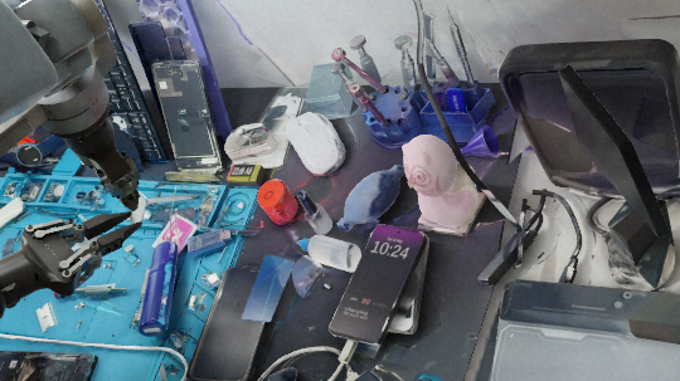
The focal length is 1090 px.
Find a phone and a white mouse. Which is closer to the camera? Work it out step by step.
Phone: pixel (385, 264), depth ~ 126.9 cm
White mouse: pixel (320, 161), depth ~ 140.8 cm
Depths: 126.9 < 140.8
Answer: phone
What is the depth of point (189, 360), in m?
1.32
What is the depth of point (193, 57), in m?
1.46
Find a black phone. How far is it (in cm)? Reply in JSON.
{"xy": [222, 343], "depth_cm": 130.4}
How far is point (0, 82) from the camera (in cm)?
81.0
